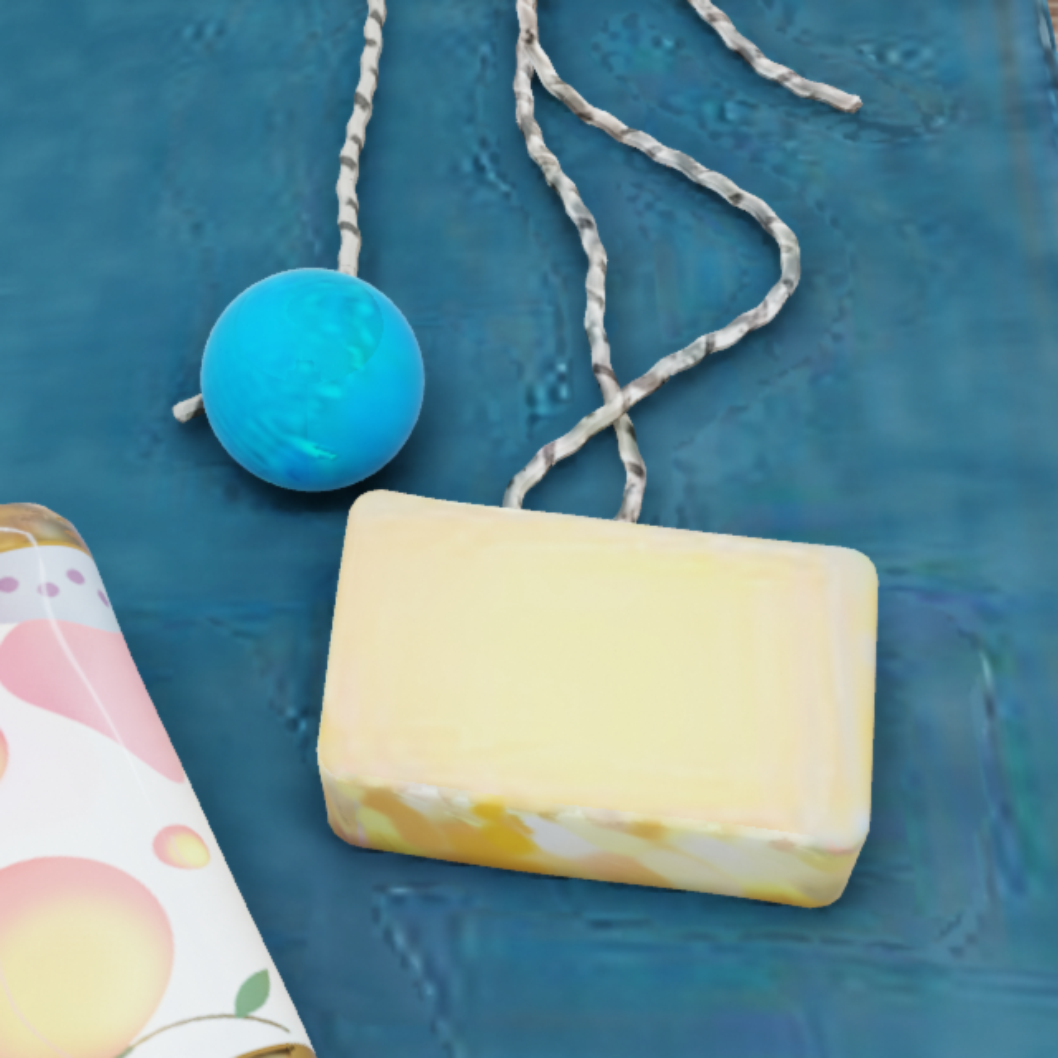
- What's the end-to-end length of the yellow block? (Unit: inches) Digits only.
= 4.3
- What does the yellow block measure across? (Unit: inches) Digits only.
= 2.9
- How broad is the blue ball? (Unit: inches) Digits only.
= 1.9
